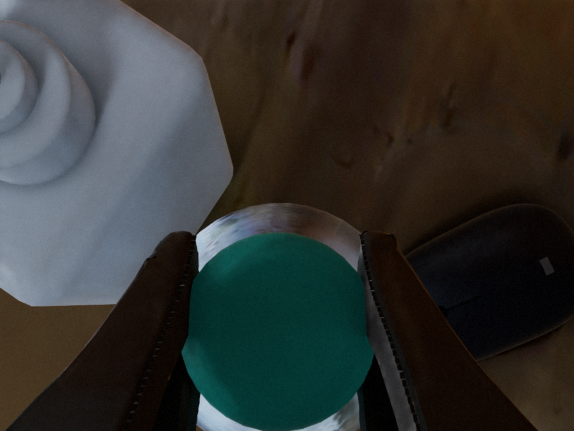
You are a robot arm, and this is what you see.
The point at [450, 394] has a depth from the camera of 6.6 cm.
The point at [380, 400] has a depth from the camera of 9.3 cm.
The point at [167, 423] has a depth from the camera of 9.1 cm.
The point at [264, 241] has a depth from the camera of 9.2 cm.
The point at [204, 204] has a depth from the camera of 27.5 cm.
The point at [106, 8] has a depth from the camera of 16.8 cm.
